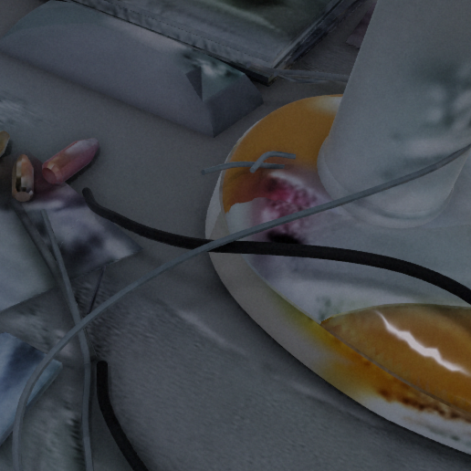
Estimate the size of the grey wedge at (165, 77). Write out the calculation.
True size ≈ 17.6 cm
Endpoints: (20, 19), (250, 112)
Apparent size = √((250 − 20)² + (112 − 19)²) = 248 px
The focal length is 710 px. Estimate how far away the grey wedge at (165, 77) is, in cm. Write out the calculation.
Depth = focal length × true size / apparent size = 710 × 17.6 / 248 = 50.4 cm
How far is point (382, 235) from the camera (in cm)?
36.1
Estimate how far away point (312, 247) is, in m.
0.308
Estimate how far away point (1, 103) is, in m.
0.471
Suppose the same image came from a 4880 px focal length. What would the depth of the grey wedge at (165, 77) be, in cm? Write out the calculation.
Depth = focal length × true size / apparent size = 4880 × 17.6 / 248 = 346.3 cm
